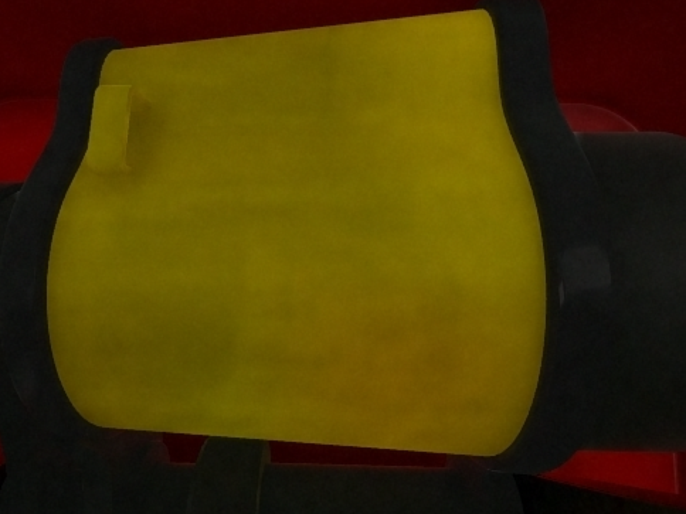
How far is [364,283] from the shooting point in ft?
0.144

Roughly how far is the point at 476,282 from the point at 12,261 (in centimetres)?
4.9

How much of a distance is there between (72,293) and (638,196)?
0.202ft

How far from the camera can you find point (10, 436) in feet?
0.191

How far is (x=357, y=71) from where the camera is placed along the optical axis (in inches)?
2.19

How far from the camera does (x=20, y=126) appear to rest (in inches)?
3.84

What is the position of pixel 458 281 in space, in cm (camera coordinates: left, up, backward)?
(-1.1, -0.2, -4.4)

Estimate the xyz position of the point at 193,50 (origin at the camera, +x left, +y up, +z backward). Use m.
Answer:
(0.021, 0.028, -0.056)

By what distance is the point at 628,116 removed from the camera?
0.111 meters

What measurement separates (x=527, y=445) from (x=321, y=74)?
0.165ft

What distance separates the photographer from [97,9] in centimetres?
6.9

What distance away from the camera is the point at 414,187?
0.047 meters

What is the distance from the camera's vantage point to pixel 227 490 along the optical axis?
0.062 metres

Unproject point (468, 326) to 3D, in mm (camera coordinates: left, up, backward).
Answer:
(-12, -7, -44)

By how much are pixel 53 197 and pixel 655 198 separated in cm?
6.6

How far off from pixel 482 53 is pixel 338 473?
0.067m

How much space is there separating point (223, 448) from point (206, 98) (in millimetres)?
54

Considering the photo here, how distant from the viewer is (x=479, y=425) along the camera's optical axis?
0.160 ft
